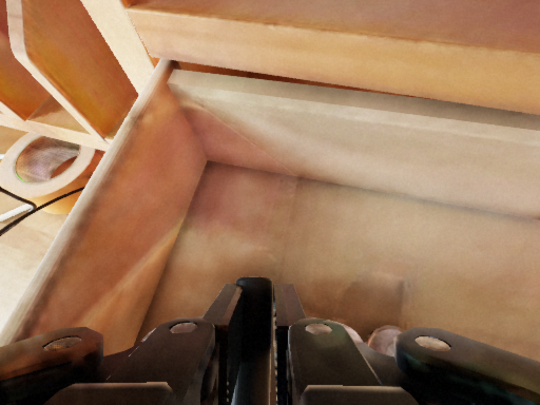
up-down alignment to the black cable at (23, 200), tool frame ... up: 47 mm
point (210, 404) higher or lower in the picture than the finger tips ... lower
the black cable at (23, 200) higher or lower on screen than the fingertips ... higher
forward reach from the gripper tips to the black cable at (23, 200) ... 139 mm
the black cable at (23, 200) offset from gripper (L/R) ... left: 221 mm
